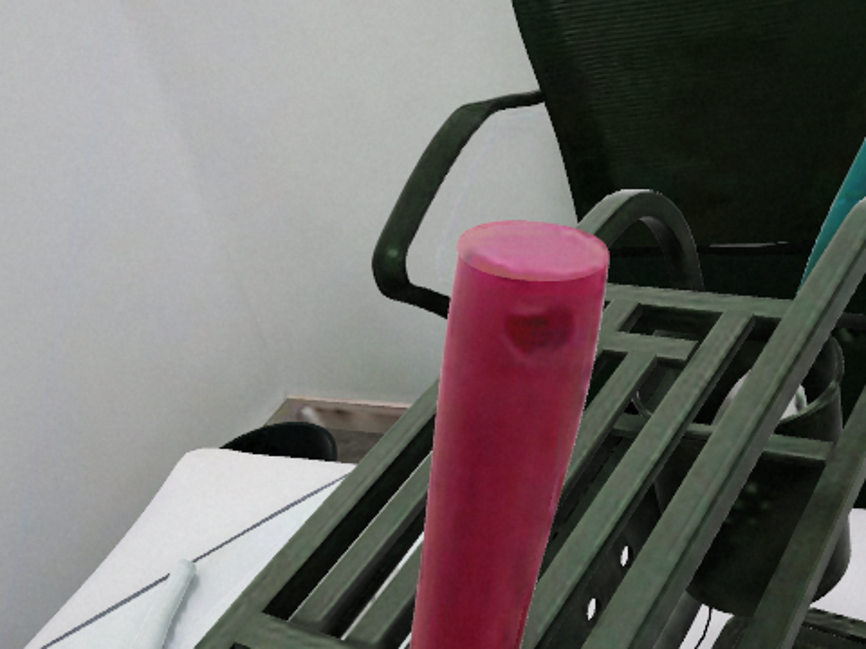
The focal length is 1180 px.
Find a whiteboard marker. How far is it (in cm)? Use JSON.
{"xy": [159, 617], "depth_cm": 65.4}
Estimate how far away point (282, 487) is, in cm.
76.6
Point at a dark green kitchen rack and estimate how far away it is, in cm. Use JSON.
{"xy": [637, 604], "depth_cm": 24.5}
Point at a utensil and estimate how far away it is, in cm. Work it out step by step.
Pixel: (486, 590)
Endpoints: (435, 429), (573, 447)
Span in pixels = sqrt((573 - 435)^2 + (447 - 429)^2) = 139 px
Actual span: about 2.2 cm
Distance = focal length * actual span / span in pixels = 1180 * 2.2 / 139 = 18.7 cm
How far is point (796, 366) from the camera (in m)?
0.30
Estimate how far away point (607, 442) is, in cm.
40.8
